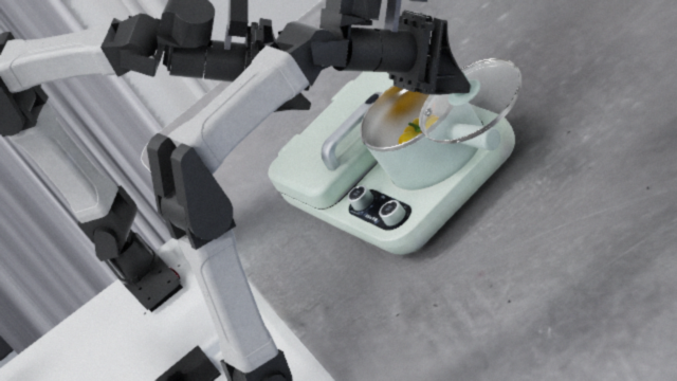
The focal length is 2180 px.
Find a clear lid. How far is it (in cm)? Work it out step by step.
Location: (465, 123)
Opposite edges: (427, 138), (516, 65)
Apparent size = √((516 − 427)² + (138 − 65)²) = 115 px
Physical size ≈ 15.6 cm
Distance from the camera = focal length × physical size ÷ apparent size = 2180 × 15.6 ÷ 115 = 295.7 cm
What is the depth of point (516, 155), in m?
3.166
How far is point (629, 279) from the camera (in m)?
2.833
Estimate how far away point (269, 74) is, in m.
2.751
